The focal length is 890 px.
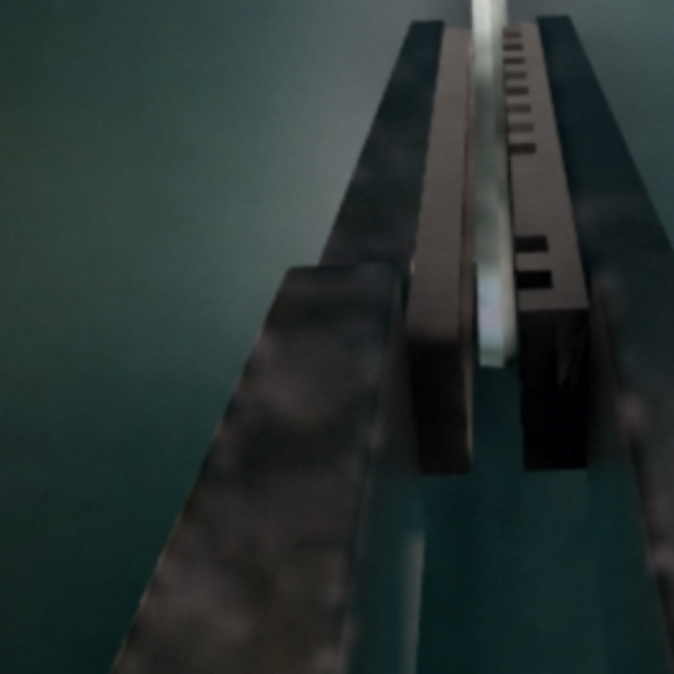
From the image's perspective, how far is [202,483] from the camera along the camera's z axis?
35 mm

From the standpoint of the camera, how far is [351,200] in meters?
0.060

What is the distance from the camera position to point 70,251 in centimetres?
11.3

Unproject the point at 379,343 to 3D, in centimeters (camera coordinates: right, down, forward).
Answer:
(0.2, 0.0, 4.1)

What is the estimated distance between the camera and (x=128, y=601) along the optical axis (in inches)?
4.66

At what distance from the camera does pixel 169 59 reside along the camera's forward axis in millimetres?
108

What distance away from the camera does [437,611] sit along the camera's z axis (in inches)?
4.40

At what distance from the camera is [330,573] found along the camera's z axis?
31 millimetres

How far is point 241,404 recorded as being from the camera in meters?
0.039

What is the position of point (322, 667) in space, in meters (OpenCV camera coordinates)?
(0.000, 0.010, 0.029)

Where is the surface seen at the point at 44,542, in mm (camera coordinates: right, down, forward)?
(-33, 23, 119)

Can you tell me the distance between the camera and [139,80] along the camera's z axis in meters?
0.109
